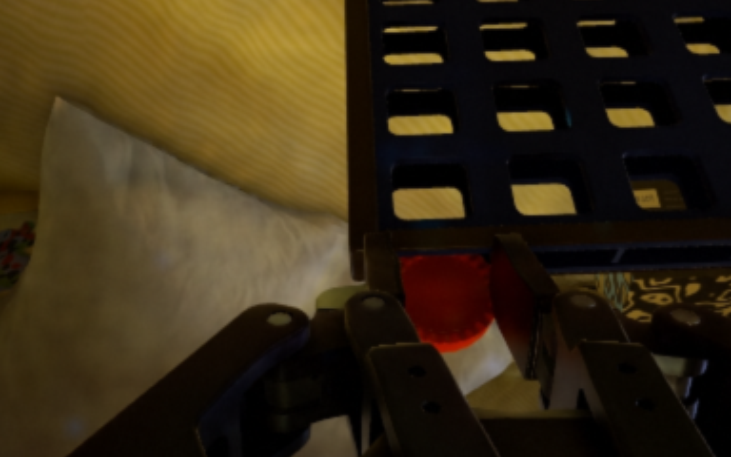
Question: camera distance: the surface at column 404, row 393 less than the surface at column 608, row 18? True or false?
Answer: true

Question: How much farther than the surface at column 495, row 419 is the surface at column 486, row 124 from the camera? Tell me briefly.
Answer: Roughly 0.103 m.

Question: Quick sanity check: the surface at column 256, row 398 more than 0.06 m out from the camera? True or false?
Answer: true

Question: Please determine whether the surface at column 650, row 429 is closer to the camera than the surface at column 722, row 69. True or false?
Answer: true

